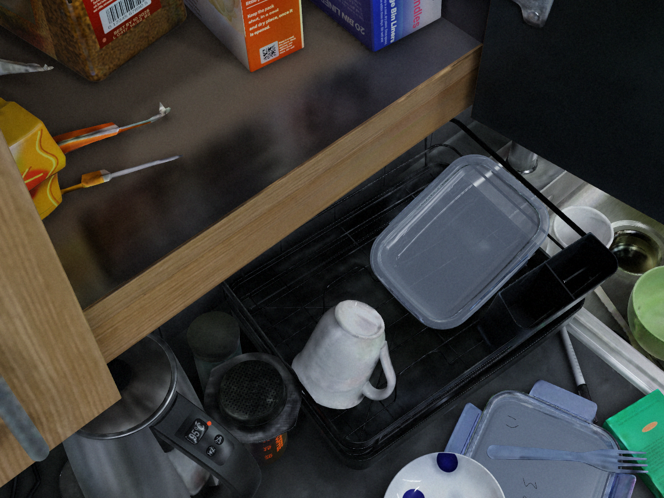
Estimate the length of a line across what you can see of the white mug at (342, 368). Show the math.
True size ≈ 11.8 cm
Edges: (329, 308), (351, 407)
Apparent size = sqrt((351 - 329)^2 + (407 - 308)^2) = 101 px
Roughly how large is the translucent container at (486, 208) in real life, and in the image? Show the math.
True size ≈ 20.8 cm
Edges: (398, 301), (520, 182)
Apparent size = sqrt((520 - 398)^2 + (301 - 182)^2) = 170 px
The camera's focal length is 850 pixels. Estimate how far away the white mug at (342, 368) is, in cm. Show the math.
Distance = focal length * true size / apparent size = 850 * 11.8 / 101 = 99.3 cm
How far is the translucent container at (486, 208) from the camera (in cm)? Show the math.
Distance = focal length * true size / apparent size = 850 * 20.8 / 170 = 104.0 cm
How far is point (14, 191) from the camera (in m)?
0.337
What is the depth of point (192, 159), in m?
0.525
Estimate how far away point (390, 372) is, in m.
0.951
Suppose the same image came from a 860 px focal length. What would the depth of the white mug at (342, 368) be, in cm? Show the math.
Distance = focal length * true size / apparent size = 860 * 11.8 / 101 = 100.5 cm
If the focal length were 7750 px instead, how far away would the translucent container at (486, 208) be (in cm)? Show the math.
Distance = focal length * true size / apparent size = 7750 * 20.8 / 170 = 948.2 cm
